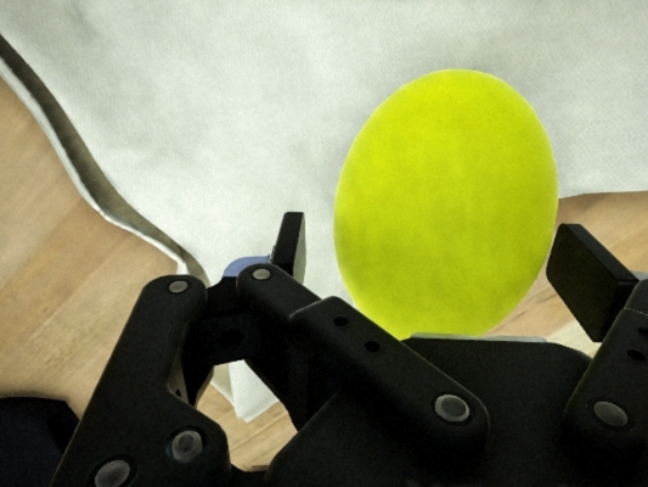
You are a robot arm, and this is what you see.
What's the 3D distance the yellow ball at [449, 207] to the spot at pixel [269, 340]?
A: 11.9 centimeters
B: 5.6 centimeters
-> B
Between the spot at pixel [534, 442] and the yellow ball at [449, 207], which is nearer the lens?
A: the spot at pixel [534, 442]
B: the yellow ball at [449, 207]
-> A
which is deeper the spot at pixel [356, 452] or the spot at pixel [112, 240]
A: the spot at pixel [112, 240]
B: the spot at pixel [356, 452]
-> A
Tell me how far it is between the spot at pixel [356, 452] and the spot at pixel [112, 240].
A: 18.6 centimeters
B: 8.5 centimeters
-> A
How far off is the spot at pixel [13, 239] from whoever took this picture?
A: 22.4 centimeters
B: 6.0 centimeters
C: 9.3 centimeters
D: 14.4 centimeters
-> A
Say the depth of the spot at pixel [377, 214].
A: 3.5 centimeters
B: 12.5 centimeters
C: 6.7 centimeters
-> B
Estimate the distance from the camera to the spot at pixel [269, 340].
A: 24.9 centimeters
B: 11.6 centimeters
-> B
